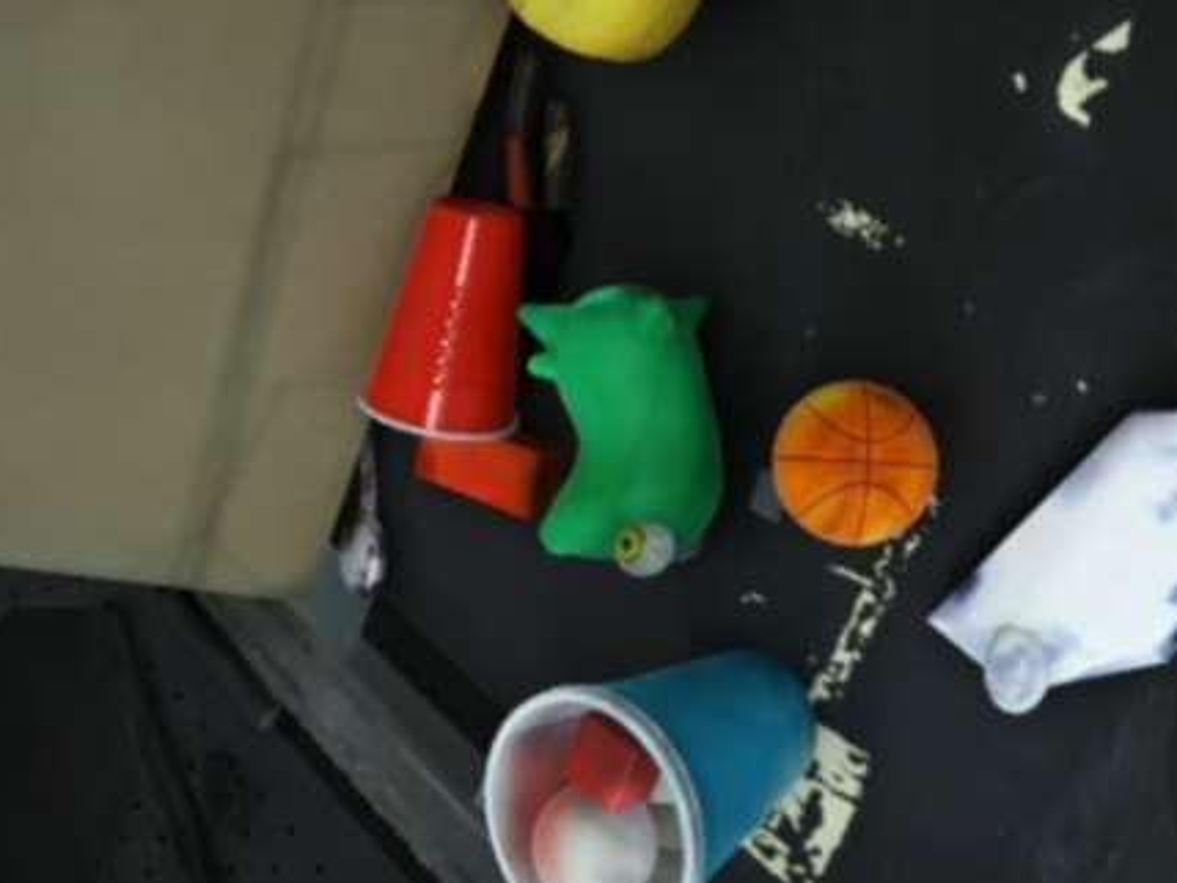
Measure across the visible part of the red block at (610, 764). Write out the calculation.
Real size ≈ 3.6 cm
Edges: (574, 736), (651, 796)
Apparent size = √((651 − 574)² + (796 − 736)²) = 98 px
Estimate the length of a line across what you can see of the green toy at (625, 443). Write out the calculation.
Real size ≈ 11.9 cm
Edges: (612, 286), (636, 574)
Apparent size = √((636 − 612)² + (574 − 286)²) = 289 px
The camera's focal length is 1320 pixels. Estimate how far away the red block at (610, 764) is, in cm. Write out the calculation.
Depth = focal length × real size ÷ apparent size = 1320 × 3.6 ÷ 98 = 48.5 cm
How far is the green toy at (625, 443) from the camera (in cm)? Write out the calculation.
Depth = focal length × real size ÷ apparent size = 1320 × 11.9 ÷ 289 = 54.4 cm
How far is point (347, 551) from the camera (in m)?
0.698
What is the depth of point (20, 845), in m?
0.092
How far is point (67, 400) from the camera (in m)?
0.599
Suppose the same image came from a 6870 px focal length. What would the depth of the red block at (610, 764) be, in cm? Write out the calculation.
Depth = focal length × real size ÷ apparent size = 6870 × 3.6 ÷ 98 = 252.4 cm
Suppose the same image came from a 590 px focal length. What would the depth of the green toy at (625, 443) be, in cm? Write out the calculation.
Depth = focal length × real size ÷ apparent size = 590 × 11.9 ÷ 289 = 24.3 cm
